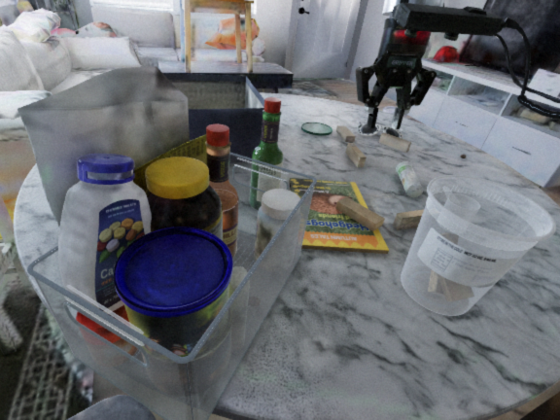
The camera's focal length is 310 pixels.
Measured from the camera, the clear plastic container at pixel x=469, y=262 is 12.8 inches away.
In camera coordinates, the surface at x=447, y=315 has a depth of 15.1 inches.
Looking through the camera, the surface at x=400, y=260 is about 17.9 inches away.
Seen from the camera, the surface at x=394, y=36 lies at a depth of 19.7 inches.
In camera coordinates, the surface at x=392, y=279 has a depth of 16.6 inches.
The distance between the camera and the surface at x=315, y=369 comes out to 12.0 inches.
